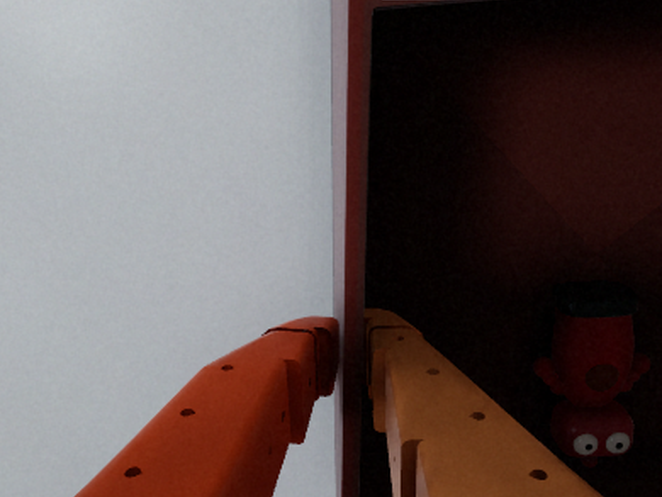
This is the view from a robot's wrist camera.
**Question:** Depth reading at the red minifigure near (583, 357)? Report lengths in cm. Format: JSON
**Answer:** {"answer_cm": 11.8}

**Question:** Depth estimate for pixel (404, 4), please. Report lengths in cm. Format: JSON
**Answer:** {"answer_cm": 5.8}

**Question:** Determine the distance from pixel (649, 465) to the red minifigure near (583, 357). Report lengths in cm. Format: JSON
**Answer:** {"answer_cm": 4.7}

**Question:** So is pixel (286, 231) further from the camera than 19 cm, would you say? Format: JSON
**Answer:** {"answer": false}

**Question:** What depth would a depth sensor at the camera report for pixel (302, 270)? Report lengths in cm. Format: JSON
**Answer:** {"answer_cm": 13.8}

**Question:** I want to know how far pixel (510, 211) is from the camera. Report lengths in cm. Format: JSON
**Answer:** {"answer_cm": 12.0}

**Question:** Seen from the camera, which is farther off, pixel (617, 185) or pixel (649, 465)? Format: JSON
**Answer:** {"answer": "pixel (649, 465)"}

